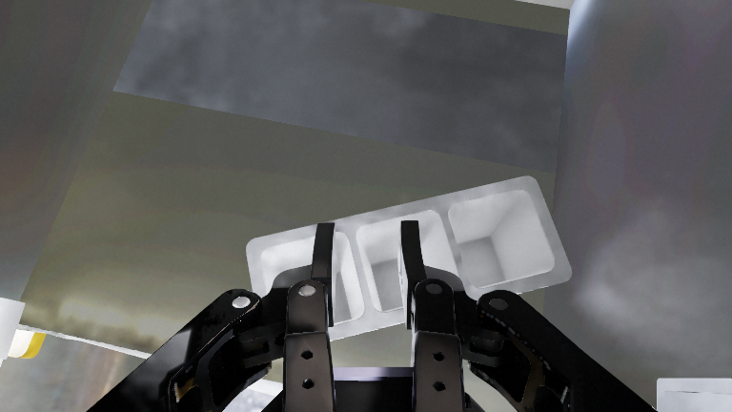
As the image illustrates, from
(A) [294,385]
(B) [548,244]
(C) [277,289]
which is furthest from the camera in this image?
(B) [548,244]

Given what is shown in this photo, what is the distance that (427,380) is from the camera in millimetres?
111

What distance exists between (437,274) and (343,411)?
0.209ft

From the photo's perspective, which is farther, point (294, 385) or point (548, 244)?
point (548, 244)

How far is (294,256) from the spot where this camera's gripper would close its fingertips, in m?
0.052

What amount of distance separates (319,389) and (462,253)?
0.171m

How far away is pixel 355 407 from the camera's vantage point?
111mm

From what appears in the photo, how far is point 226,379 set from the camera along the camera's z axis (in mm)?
145

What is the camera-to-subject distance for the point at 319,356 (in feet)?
0.384

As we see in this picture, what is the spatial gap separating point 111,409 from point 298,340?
44 millimetres

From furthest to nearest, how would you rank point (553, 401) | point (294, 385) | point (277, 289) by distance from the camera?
point (277, 289) → point (553, 401) → point (294, 385)

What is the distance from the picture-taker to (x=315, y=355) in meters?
0.117

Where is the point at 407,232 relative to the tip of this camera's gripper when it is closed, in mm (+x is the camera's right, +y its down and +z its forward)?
(14, -5, -13)

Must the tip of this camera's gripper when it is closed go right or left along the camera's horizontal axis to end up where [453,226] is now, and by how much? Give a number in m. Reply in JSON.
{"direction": "right", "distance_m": 0.043}

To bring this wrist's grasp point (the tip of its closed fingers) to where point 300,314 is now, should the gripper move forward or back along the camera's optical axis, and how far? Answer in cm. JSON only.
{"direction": "back", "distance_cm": 5.5}

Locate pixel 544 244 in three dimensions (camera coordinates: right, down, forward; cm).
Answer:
(8.0, 1.7, 21.6)

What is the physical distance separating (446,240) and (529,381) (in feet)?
0.305

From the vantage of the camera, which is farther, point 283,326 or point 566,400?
point 283,326

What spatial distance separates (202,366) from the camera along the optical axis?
0.411ft

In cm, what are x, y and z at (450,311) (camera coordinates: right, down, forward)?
(2.4, 3.0, 13.7)

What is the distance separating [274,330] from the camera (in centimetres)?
14.2

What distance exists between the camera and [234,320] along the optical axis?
13.4 cm

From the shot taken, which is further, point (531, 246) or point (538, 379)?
point (531, 246)

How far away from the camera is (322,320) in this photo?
0.133 meters

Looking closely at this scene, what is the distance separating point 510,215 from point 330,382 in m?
0.159

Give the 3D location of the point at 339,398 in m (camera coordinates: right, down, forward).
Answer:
(-0.006, 0.045, 0.113)

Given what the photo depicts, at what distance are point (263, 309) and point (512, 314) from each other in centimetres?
7.2
